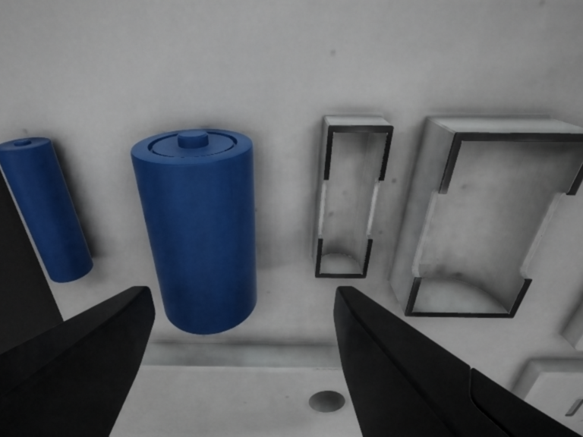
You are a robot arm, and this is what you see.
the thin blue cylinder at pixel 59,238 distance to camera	4.2 inches
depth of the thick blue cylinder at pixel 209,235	3.4 inches
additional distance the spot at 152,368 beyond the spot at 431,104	1.4 inches
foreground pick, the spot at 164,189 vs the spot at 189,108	the spot at 164,189
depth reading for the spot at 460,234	5.0 inches
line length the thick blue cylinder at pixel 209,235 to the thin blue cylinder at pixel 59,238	2.4 inches
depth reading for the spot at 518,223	4.5 inches
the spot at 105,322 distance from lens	2.4 inches
